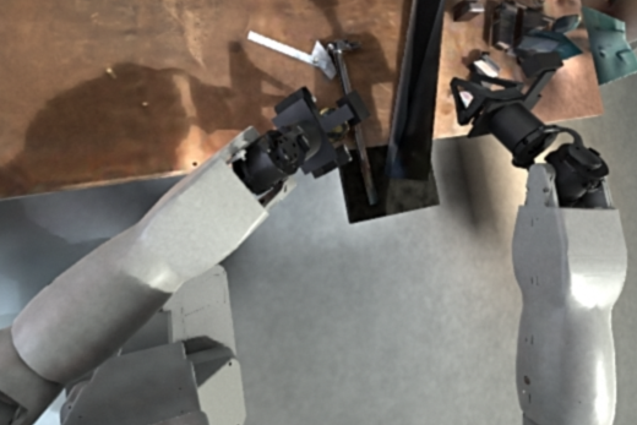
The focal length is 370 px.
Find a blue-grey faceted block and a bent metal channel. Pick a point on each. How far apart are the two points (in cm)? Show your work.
Blue-grey faceted block: at (537, 44), depth ≈ 82.5 cm
Bent metal channel: at (409, 136), depth ≈ 71.1 cm
Offset across the image ≈ 38.7 cm
Depth offset = 82.5 − 71.1 = 11.4 cm
Distance = √(offset across the image² + depth offset²) = √(38.7² + 11.4²) = 40.3 cm
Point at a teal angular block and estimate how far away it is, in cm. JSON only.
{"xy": [565, 44], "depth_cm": 84.7}
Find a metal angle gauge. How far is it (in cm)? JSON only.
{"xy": [317, 59], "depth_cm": 66.4}
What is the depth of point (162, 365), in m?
0.673
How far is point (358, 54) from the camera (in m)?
0.711
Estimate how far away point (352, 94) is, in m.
0.507
